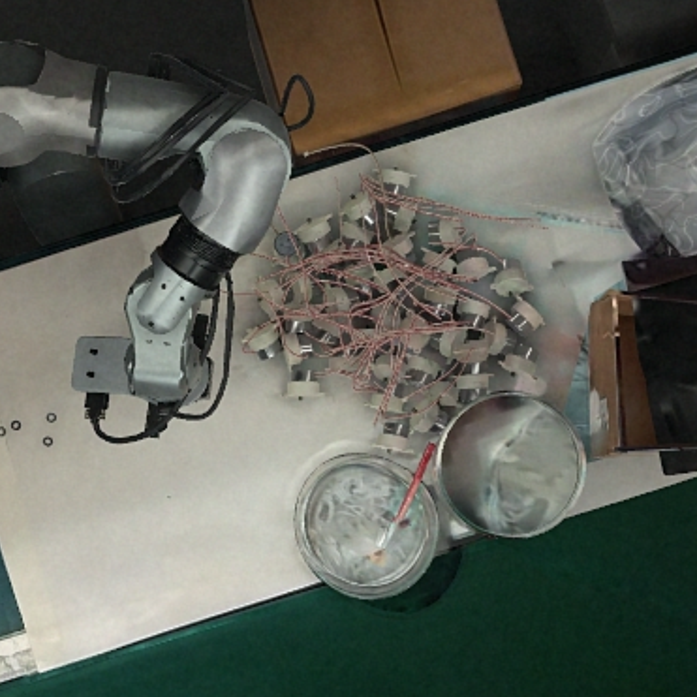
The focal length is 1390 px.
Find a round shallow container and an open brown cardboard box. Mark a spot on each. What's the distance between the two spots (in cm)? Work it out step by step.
Round shallow container: pixel (356, 560), depth: about 133.1 cm
Open brown cardboard box: pixel (615, 374), depth: about 124.5 cm
Offset in the image plane: about 29.0 cm
Depth offset = 133.1 - 124.5 = 8.6 cm
Straight-line distance = sqrt(offset in the image plane^2 + depth offset^2) = sqrt(29.0^2 + 8.6^2) = 30.2 cm
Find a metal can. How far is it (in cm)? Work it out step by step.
Position in the image: (530, 472)
Edges: (456, 413), (563, 520)
Span in the image = sqrt((563 - 456)^2 + (520 - 413)^2) = 151 px
Real span: about 13.4 cm
Distance = focal length * real span / span in the image = 1390 * 13.4 / 151 = 123.4 cm
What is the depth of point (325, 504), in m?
1.336
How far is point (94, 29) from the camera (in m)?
2.124
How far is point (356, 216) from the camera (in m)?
1.337
